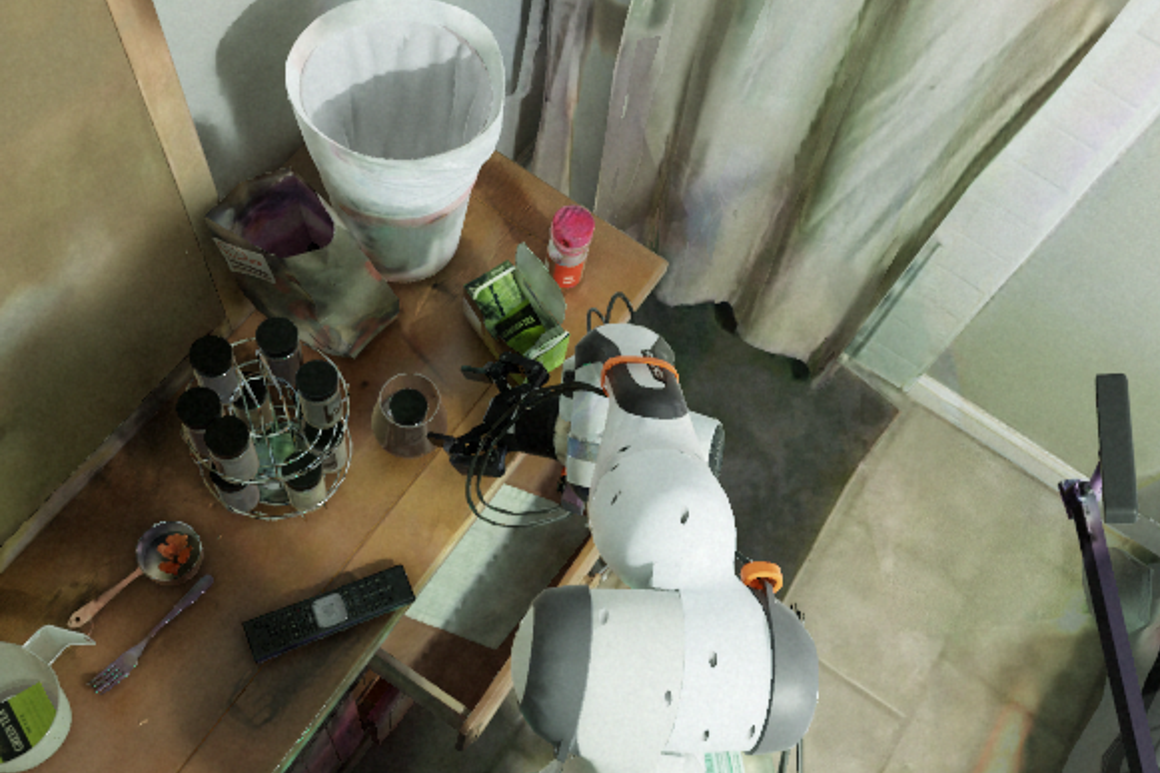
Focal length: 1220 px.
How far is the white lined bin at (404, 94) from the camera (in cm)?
138.7
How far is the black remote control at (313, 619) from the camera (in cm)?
134.0
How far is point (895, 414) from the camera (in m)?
2.68
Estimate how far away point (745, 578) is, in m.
0.89
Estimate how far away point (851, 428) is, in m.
2.65
